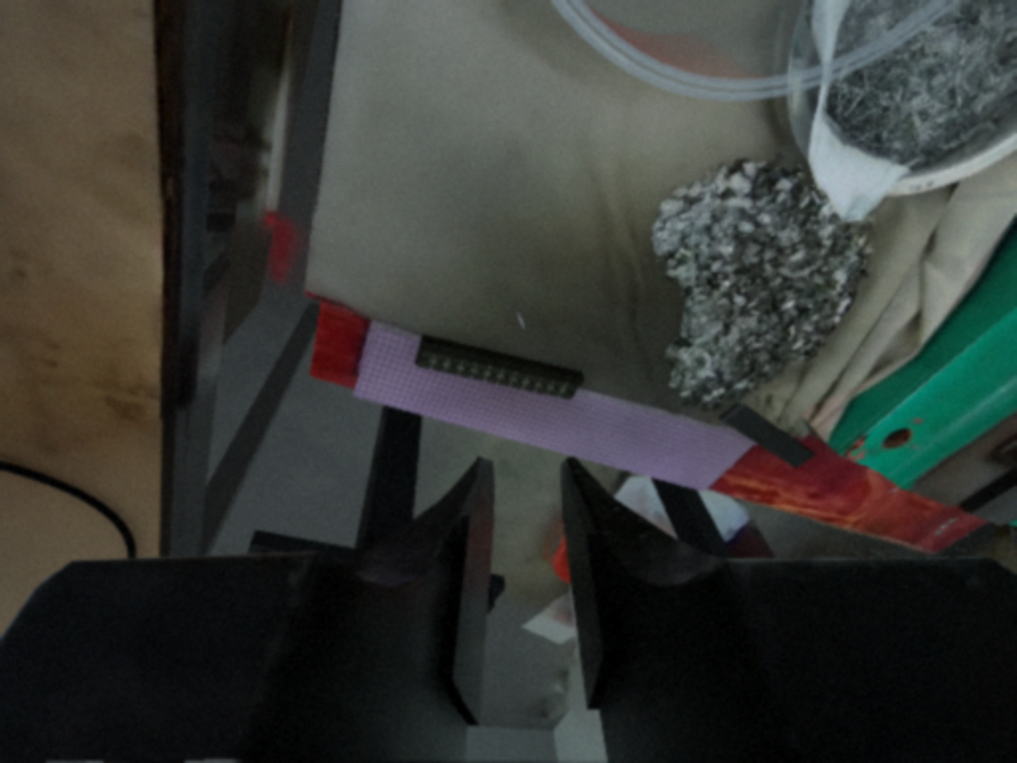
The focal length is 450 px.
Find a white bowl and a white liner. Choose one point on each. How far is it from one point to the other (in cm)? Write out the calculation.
White bowl: at (994, 128), depth ≈ 19.1 cm
White liner: at (835, 152), depth ≈ 18.4 cm
Offset in the image plane ≈ 7.3 cm
Depth offset = 19.1 - 18.4 = 0.7 cm
Straight-line distance = sqrt(offset in the image plane^2 + depth offset^2) = sqrt(7.3^2 + 0.7^2) = 7.3 cm
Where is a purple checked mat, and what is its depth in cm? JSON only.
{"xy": [624, 440], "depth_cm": 30.1}
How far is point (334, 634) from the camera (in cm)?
3.6
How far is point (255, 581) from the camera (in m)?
0.031
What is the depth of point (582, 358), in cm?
25.9
